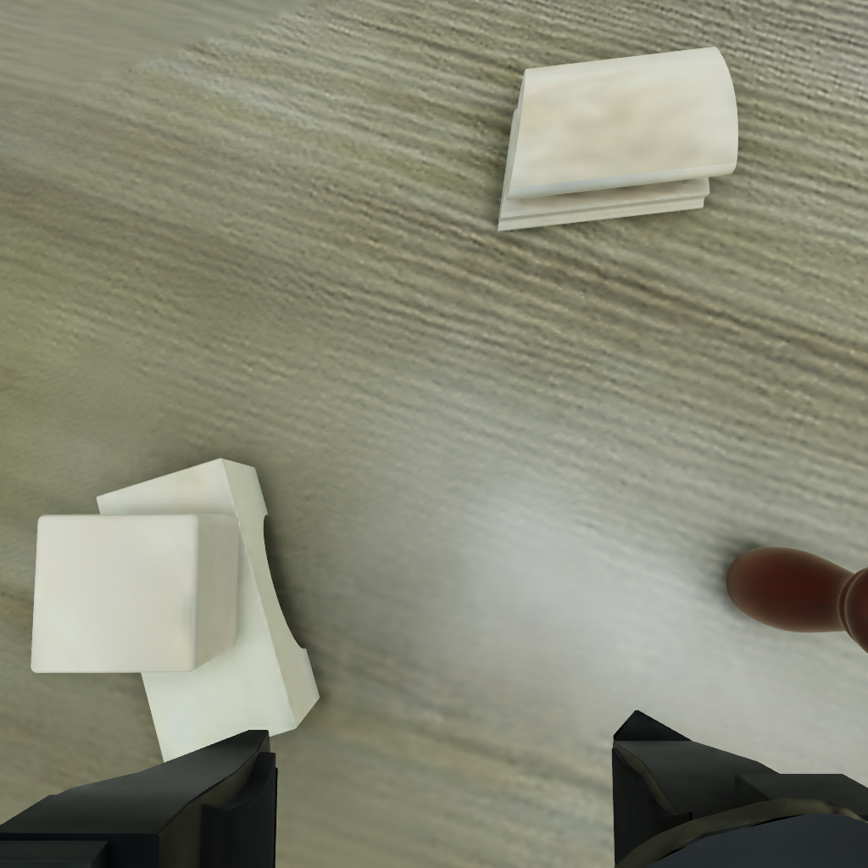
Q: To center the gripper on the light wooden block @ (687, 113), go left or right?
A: Right.
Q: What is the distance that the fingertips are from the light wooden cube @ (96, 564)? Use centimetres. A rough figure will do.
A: I estimate 8 centimetres.
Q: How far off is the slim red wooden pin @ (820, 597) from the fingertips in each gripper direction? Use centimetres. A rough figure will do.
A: I'd say 7 centimetres right, 3 centimetres up and 4 centimetres forward.
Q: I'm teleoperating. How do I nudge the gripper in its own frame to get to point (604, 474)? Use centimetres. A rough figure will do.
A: Using the gripper's own axes, the move from the fingertips to point (604, 474) is 4 centimetres right, 5 centimetres up and 8 centimetres forward.
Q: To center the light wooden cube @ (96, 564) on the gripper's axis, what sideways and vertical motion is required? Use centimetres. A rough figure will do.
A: The sideways and vertical offset from the gripper's axis to the light wooden cube @ (96, 564) is 6 centimetres left and 3 centimetres up.
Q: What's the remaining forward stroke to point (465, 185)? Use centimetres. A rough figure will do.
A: I'd say 8 centimetres.
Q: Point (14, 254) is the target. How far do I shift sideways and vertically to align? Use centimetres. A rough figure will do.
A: You'd go 11 centimetres left and 11 centimetres up.
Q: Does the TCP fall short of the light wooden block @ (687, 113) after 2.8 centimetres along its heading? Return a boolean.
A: True
